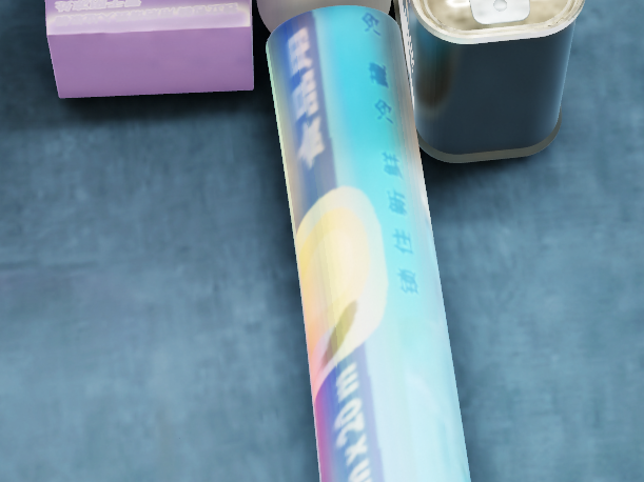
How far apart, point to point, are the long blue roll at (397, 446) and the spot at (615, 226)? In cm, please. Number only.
12.6
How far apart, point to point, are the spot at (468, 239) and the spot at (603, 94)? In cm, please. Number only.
7.1
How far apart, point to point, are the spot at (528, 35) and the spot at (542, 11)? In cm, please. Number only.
1.2
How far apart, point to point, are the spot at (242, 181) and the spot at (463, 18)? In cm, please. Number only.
11.3
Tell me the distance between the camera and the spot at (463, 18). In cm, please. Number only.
90.8
